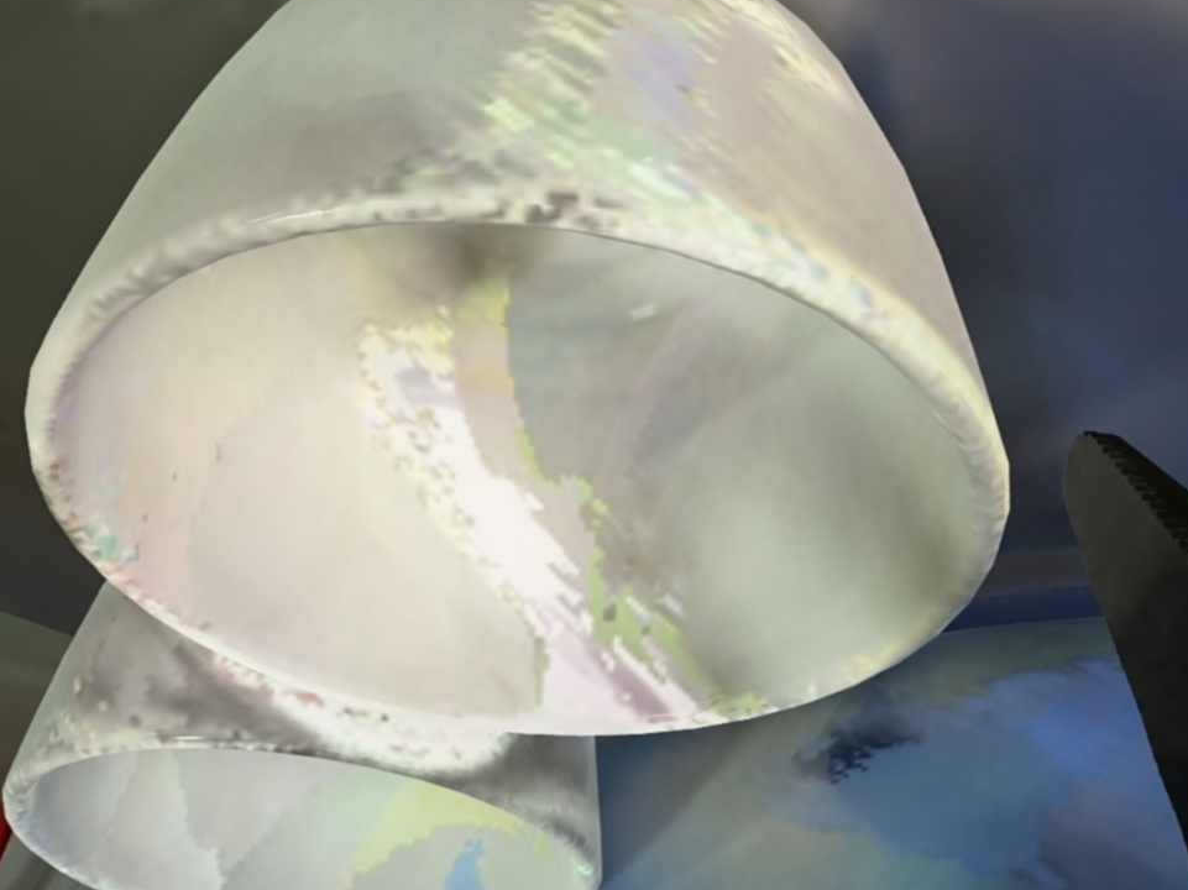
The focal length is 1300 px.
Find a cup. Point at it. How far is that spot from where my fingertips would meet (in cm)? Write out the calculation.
Where the fingertips would meet: at (519, 405), depth ≈ 10.8 cm
Cup: at (339, 340), depth ≈ 13.2 cm
Ahead = object depth - fingertip depth = 13.2 - 10.8 = 2.4 cm
Right of the fingertips ≈ -1.9 cm
Down from the fingertips ≈ -0.4 cm
Straight-line distance = √(ahead² + right² + down²) = √(2.4² + (-1.9)² + (-0.4)²) = 3.1 cm
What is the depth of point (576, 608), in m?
0.126
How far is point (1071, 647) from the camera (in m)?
0.173
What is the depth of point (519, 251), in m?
0.136
